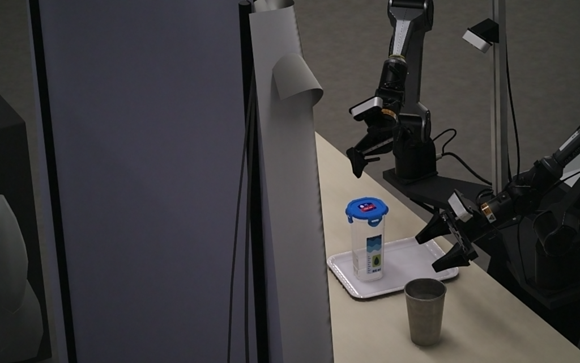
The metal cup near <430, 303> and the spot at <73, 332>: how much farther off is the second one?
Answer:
0.75 m farther.
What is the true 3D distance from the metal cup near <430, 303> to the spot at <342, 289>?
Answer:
They're about 0.32 m apart.
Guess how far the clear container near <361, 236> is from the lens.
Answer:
Maybe 4.31 m.
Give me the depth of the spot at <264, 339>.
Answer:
Approximately 3.68 m.
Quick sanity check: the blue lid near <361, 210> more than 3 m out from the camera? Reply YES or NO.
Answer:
YES
